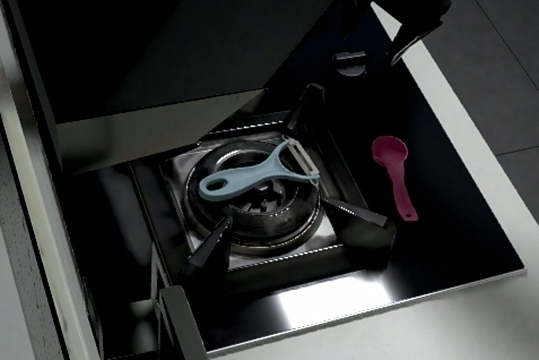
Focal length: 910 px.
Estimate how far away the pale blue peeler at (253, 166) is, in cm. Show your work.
Actual size ~ 10.4 cm
Opposite edges: (213, 173), (310, 158)
Size in pixels = sqrt((310 - 213)**2 + (173 - 158)**2) = 98 px
Depth = focal length * actual size / size in pixels = 910 * 10.4 / 98 = 96.6 cm
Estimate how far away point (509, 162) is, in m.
2.235
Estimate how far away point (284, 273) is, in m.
0.899
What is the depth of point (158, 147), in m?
0.526
